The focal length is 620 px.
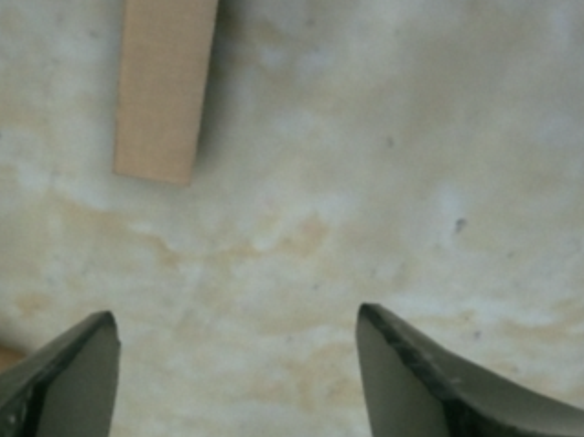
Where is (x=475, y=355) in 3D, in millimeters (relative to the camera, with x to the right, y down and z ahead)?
(79, 60, 268)

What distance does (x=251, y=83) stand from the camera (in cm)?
20.3

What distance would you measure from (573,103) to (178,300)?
0.160m

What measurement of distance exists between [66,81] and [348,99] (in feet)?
0.300

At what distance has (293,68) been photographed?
0.202 m

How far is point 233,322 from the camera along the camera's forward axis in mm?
253

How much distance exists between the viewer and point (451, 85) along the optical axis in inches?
8.15

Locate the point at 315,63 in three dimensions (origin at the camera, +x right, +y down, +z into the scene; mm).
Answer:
(7, -49, 201)

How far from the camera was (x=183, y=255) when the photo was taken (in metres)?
0.235

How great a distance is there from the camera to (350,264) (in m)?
0.241

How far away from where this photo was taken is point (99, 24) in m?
0.192

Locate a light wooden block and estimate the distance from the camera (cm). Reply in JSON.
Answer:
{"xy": [162, 39], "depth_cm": 18.0}

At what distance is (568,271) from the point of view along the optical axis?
0.812ft
